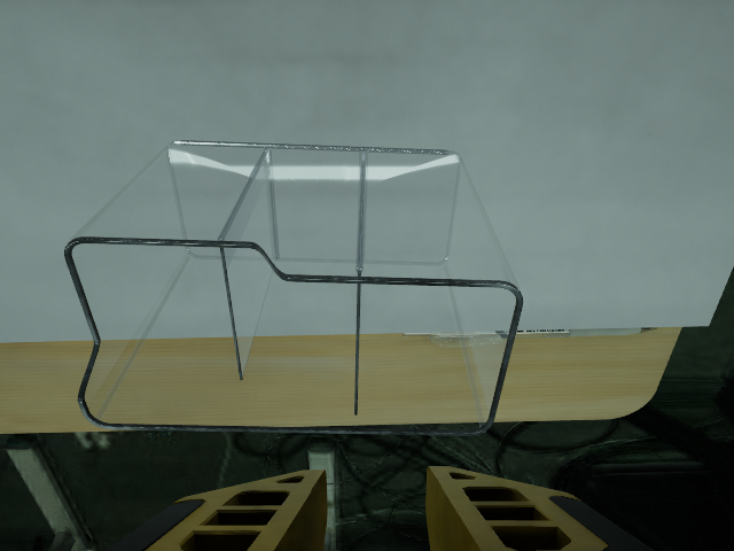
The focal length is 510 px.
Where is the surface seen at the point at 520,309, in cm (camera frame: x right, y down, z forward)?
(4.1, 0.9, 13.7)

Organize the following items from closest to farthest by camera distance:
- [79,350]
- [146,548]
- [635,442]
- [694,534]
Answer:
[146,548], [79,350], [694,534], [635,442]

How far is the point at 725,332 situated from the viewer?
44.46 inches

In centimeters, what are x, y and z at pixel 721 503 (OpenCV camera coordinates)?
(88.7, 56.8, 125.4)

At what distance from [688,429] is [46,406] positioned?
1211mm

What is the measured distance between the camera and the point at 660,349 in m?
0.306

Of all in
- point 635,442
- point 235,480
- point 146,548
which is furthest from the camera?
point 235,480

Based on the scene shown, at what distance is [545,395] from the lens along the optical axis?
0.329m

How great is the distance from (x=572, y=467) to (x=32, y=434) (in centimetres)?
139.3

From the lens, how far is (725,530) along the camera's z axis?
47.15 inches

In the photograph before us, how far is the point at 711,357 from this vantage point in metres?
1.173

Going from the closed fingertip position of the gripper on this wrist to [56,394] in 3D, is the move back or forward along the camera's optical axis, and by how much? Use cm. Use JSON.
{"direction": "forward", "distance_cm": 20.2}

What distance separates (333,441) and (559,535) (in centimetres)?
128.2

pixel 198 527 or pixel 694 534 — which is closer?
pixel 198 527

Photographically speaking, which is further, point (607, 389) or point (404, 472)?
point (404, 472)

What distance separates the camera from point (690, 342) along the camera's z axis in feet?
3.761

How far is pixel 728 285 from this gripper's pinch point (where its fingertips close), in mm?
1198

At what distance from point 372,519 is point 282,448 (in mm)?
416

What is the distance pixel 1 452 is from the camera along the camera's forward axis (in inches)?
53.34

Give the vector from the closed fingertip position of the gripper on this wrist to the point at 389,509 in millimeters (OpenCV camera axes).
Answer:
(65, 637, 1385)

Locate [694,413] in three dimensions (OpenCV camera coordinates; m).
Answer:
(0.836, 0.352, 1.283)

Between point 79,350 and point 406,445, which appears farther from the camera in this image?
point 406,445

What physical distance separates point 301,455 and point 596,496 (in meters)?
0.768

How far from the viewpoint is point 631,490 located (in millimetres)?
1280

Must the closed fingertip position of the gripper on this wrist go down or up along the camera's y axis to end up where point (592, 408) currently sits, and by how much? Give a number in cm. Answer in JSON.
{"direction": "down", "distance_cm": 3.3}

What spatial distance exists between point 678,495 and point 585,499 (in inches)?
9.58

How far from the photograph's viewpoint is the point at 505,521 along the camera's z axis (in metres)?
0.085
